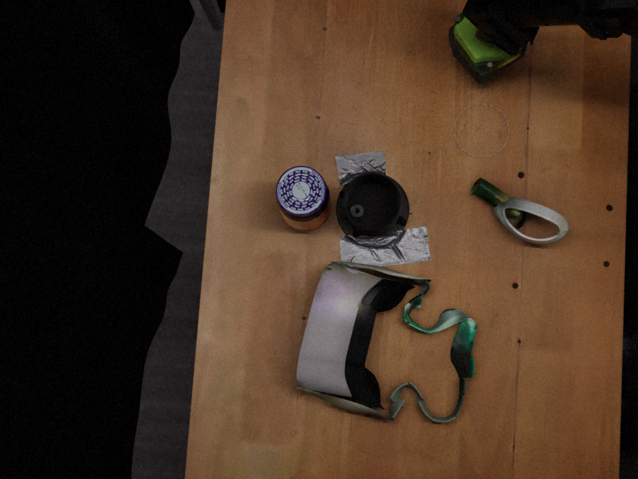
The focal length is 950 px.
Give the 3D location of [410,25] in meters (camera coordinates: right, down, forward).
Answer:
(0.135, -0.314, 1.392)

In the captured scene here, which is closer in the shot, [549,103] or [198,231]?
[549,103]

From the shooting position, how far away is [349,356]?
1255mm

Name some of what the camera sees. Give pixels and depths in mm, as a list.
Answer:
- white vr headset (319, 355): 1249 mm
- black jar holder (383, 194): 1354 mm

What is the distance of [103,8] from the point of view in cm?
171.5

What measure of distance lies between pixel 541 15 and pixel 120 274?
99.1 centimetres

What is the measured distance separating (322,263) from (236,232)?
13.1cm

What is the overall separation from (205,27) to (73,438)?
1077 mm

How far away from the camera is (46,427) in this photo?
60.98 inches

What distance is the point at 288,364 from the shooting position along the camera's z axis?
1329 mm

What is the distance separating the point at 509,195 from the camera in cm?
135.0

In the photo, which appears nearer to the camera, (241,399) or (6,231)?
(6,231)

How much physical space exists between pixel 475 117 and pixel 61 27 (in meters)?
0.649

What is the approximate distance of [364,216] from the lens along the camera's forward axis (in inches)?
53.17

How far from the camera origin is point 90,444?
1.820 metres

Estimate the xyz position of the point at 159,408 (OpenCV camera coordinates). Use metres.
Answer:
(-0.367, 0.389, 2.183)

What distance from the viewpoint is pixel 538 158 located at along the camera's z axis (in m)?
1.356

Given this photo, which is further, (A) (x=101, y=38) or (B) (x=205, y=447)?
(A) (x=101, y=38)
